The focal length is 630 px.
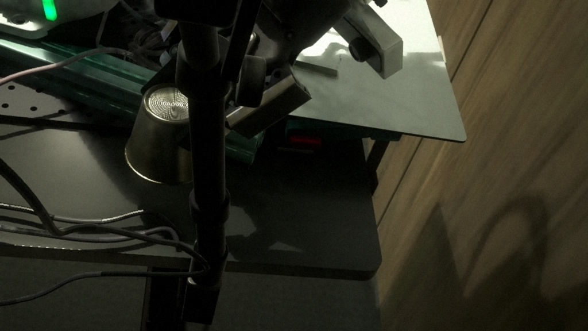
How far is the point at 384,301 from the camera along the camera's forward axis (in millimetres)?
1385

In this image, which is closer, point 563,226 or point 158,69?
point 158,69

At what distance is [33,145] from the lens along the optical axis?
58.5 cm

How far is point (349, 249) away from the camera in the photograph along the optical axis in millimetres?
583

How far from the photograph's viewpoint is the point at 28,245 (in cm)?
51.6

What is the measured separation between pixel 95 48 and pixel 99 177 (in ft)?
0.434

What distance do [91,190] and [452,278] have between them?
2.177ft

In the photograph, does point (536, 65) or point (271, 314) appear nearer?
point (536, 65)

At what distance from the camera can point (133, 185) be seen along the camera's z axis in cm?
57.9

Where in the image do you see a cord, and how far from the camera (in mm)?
(53, 217), 523 mm

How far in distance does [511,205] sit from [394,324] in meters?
0.514

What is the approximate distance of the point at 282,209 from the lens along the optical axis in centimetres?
59.7

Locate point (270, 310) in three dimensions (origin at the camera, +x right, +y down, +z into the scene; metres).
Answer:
(-0.051, 0.310, 1.357)

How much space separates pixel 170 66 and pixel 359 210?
0.231 m

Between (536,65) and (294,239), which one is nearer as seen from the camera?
(294,239)

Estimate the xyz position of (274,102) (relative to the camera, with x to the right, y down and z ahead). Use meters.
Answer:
(-0.014, -0.046, 0.458)

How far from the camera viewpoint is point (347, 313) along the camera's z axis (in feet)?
4.550

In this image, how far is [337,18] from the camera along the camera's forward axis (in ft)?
1.578
